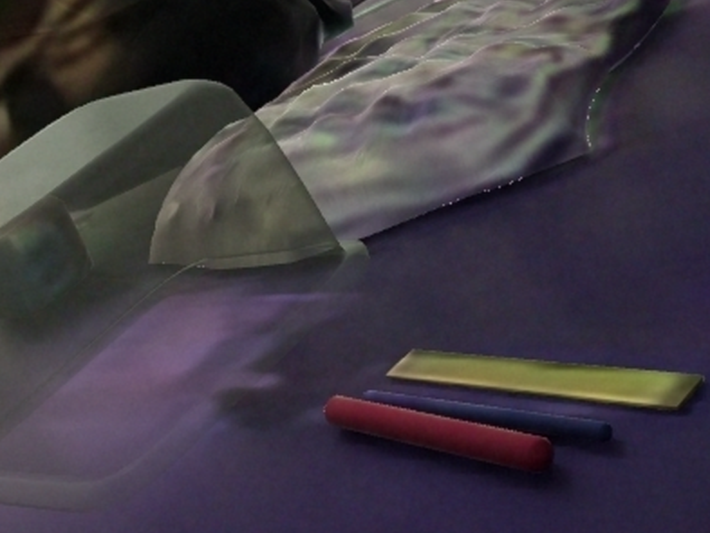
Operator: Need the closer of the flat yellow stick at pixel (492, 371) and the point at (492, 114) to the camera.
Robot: flat yellow stick at pixel (492, 371)
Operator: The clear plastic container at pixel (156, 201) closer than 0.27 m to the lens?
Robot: No
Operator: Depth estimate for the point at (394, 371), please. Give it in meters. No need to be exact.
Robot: 0.61
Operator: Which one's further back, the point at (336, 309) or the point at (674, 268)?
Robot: point at (336, 309)
